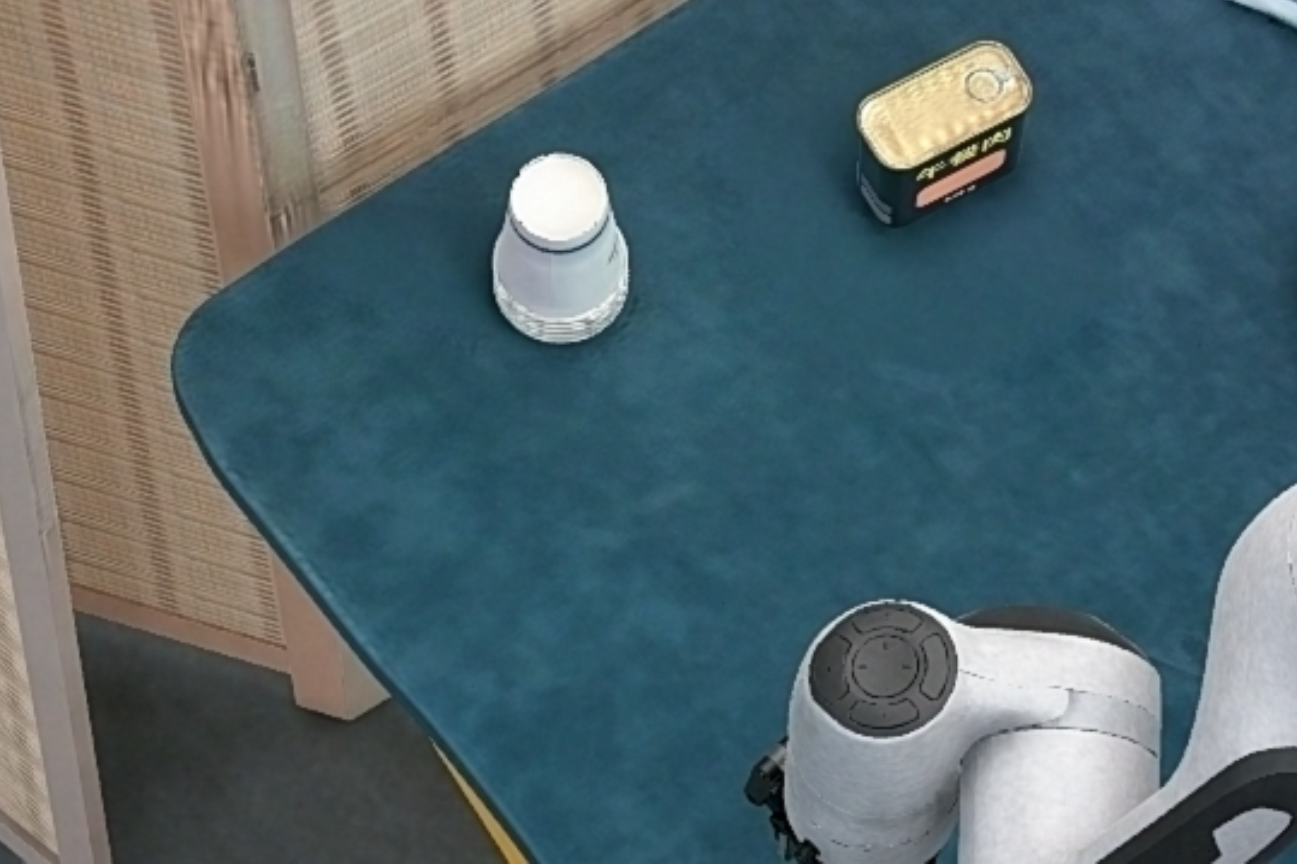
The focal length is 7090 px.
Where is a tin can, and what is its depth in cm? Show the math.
Location: (978, 92)
Opposite edges: (856, 176), (1032, 86)
Span in pixels = √((1032 - 856)² + (176 - 86)²) = 198 px
Actual span ≈ 11.3 cm
Distance = focal length · actual span / span in pixels = 7090 · 11.3 / 198 = 404.6 cm
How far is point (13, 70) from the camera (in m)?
3.952
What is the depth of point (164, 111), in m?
3.934
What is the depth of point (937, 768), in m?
3.386
